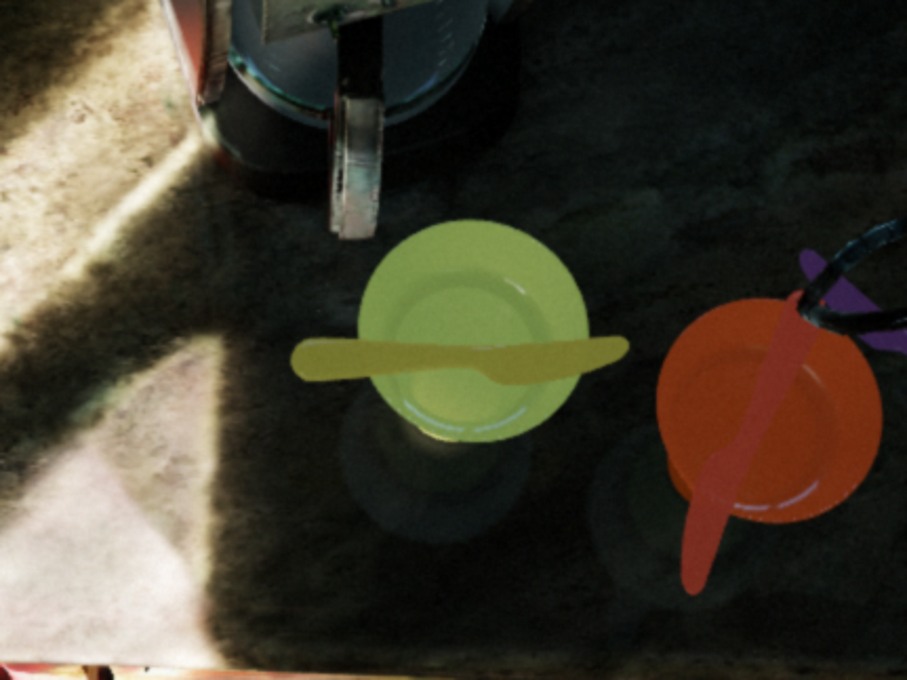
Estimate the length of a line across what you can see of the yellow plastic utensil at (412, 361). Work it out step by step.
Physical size: about 16.8 cm
Endpoints: (290, 363), (616, 360)
Apparent size = sqrt((616 - 290)^2 + (363 - 360)^2) = 326 px
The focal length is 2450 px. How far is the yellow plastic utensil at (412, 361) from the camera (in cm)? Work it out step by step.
Distance from the camera = focal length * physical size / apparent size = 2450 * 16.8 / 326 = 126.3 cm
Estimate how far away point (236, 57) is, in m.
1.35
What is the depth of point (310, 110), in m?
1.35
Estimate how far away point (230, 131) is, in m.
1.40
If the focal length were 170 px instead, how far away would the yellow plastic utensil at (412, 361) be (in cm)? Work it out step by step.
Distance from the camera = focal length * physical size / apparent size = 170 * 16.8 / 326 = 8.8 cm
